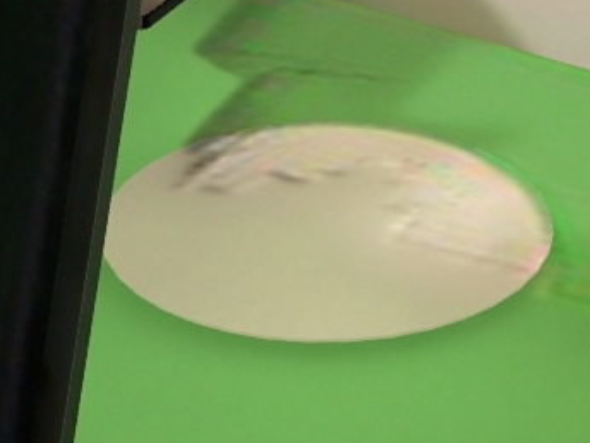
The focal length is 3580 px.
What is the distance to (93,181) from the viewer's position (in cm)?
28.2

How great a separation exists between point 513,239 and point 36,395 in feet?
0.69

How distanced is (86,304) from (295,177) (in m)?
0.22

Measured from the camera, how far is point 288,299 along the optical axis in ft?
1.55

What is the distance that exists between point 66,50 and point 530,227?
0.22m

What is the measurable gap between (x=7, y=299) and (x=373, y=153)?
9.02 inches

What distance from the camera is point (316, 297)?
47.4 cm

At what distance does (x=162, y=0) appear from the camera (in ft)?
1.47

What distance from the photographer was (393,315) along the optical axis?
0.47 m

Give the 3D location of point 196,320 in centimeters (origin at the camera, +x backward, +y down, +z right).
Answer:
(-46.9, 1.3, -1.3)

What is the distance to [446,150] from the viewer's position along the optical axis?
51.1 cm

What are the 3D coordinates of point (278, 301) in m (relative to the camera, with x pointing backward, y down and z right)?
(-0.474, 0.011, -0.002)

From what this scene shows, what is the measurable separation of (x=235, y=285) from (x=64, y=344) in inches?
7.59

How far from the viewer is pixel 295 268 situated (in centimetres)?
48.1

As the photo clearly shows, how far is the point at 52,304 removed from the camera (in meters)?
0.28

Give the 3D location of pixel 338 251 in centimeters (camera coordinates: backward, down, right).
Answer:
(-48.5, 0.4, 0.6)

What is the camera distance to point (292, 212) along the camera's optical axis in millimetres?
495
